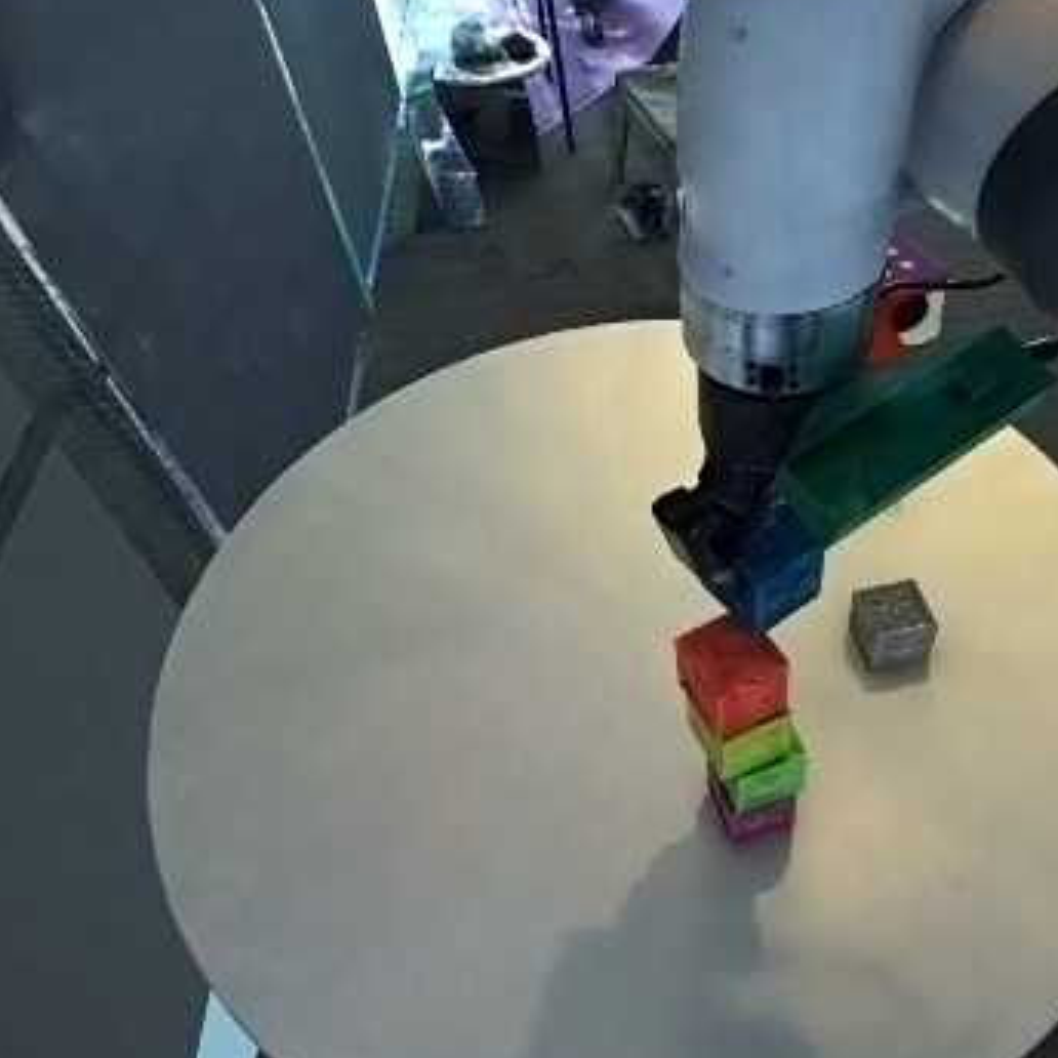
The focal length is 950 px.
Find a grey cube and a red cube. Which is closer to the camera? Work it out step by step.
Grey cube: at (875, 613), depth ~ 81.0 cm
Red cube: at (718, 662), depth ~ 60.0 cm
Depths: 60.0 < 81.0
Closer to the camera: red cube
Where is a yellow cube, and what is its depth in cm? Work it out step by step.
Position in the image: (736, 761)
Opposite edges: (695, 737), (787, 748)
Span in pixels = sqrt((787 - 695)**2 + (748 - 737)**2) = 93 px
Physical span ~ 6.5 cm
Distance from the camera = focal length * physical span / span in pixels = 950 * 6.5 / 93 = 66.4 cm
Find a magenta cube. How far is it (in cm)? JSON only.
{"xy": [751, 825], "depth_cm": 72.8}
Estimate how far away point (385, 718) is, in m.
0.85
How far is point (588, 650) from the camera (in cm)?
87.3
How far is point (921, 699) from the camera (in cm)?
81.0
